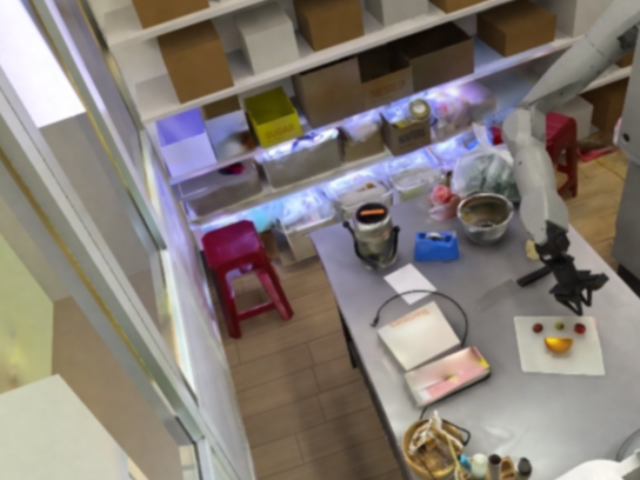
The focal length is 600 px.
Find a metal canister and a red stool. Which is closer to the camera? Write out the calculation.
Metal canister: at (370, 244), depth: about 194.0 cm
Red stool: at (222, 246), depth: about 281.2 cm
Depths: 194.0 < 281.2
Closer: metal canister
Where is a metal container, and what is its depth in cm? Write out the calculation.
Pixel: (485, 222)
Edge pixels: (464, 228), (512, 203)
Span in the image = sqrt((512 - 464)^2 + (228 - 203)^2) = 54 px
Physical span: about 17.3 cm
Distance from the camera = focal length * physical span / span in the image = 600 * 17.3 / 54 = 192.2 cm
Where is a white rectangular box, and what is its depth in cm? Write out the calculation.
Pixel: (414, 347)
Edge pixels: (390, 355), (449, 324)
Span in the image = sqrt((449 - 390)^2 + (355 - 324)^2) = 67 px
Physical span: about 19.8 cm
Distance from the camera = focal length * physical span / span in the image = 600 * 19.8 / 67 = 177.3 cm
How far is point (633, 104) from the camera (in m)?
1.56
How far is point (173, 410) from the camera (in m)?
1.54
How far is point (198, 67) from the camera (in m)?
2.48
